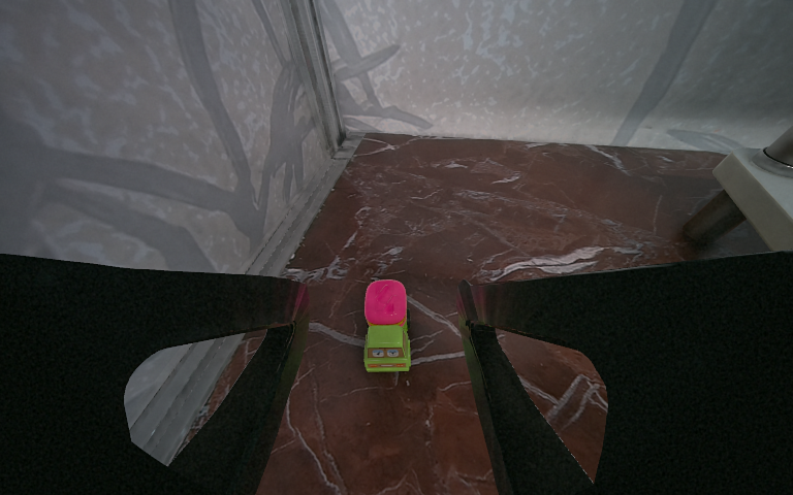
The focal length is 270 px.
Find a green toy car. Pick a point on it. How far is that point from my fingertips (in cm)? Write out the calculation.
Where the fingertips would meet: pixel (384, 310), depth ≈ 8.7 cm
Green toy car: pixel (383, 351), depth ≈ 15.0 cm
Ahead = object depth - fingertip depth = 15.0 - 8.7 = 6.3 cm
Right of the fingertips ≈ -0.3 cm
Down from the fingertips ≈ 3.8 cm
Straight-line distance = √(ahead² + right² + down²) = √(6.3² + (-0.3)² + 3.8²) = 7.4 cm
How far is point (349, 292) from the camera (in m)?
0.205
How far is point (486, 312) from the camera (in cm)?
5.8
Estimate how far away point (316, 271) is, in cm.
22.0
